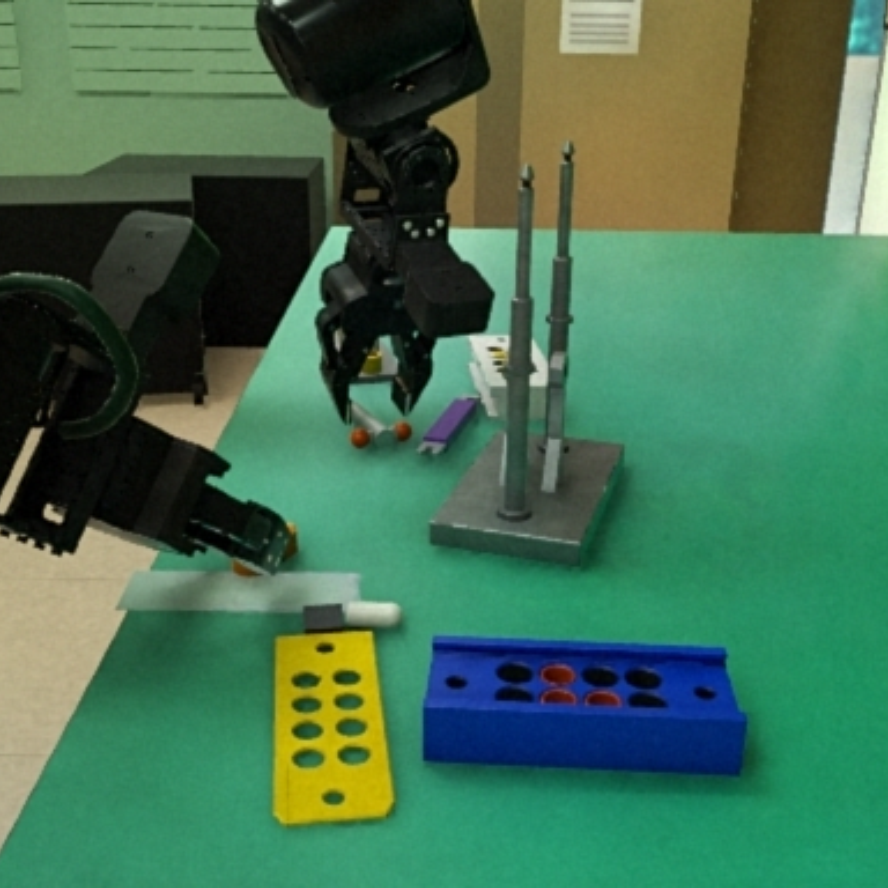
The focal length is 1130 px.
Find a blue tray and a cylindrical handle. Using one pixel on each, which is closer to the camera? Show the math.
Blue tray: pixel (482, 724), depth ≈ 52.2 cm
Cylindrical handle: pixel (385, 438), depth ≈ 89.2 cm
Depths: 52.2 < 89.2
Closer: blue tray
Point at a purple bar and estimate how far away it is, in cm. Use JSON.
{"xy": [442, 435], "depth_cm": 88.8}
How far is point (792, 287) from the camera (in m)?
1.409
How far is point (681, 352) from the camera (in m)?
1.147
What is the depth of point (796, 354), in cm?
114.6
